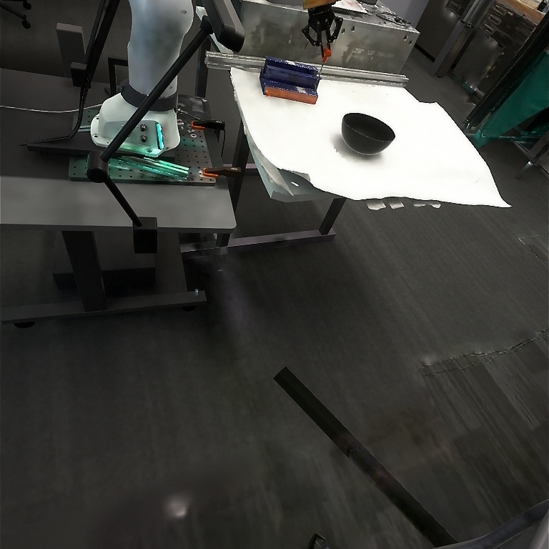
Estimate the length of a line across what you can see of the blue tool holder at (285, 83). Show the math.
True span ≈ 13.6 cm
Opposite edges: (286, 99), (293, 61)
Apparent span = √((293 - 286)² + (99 - 61)²) = 39 px
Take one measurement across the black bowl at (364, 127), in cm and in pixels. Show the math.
True span ≈ 15.7 cm
Opposite edges: (341, 122), (388, 145)
Apparent span = √((388 - 341)² + (145 - 122)²) = 52 px
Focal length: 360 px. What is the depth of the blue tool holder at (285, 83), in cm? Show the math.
Distance = focal length · true span / apparent span = 360 · 13.6 / 39 = 125.5 cm
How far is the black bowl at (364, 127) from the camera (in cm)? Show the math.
Distance = focal length · true span / apparent span = 360 · 15.7 / 52 = 108.7 cm
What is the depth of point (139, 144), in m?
0.927
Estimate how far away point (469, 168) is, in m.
1.256
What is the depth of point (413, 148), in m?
1.246
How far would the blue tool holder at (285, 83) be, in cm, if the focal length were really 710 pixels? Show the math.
Distance = focal length · true span / apparent span = 710 · 13.6 / 39 = 247.6 cm
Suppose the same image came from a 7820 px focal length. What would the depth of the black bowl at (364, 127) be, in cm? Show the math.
Distance = focal length · true span / apparent span = 7820 · 15.7 / 52 = 2361.0 cm
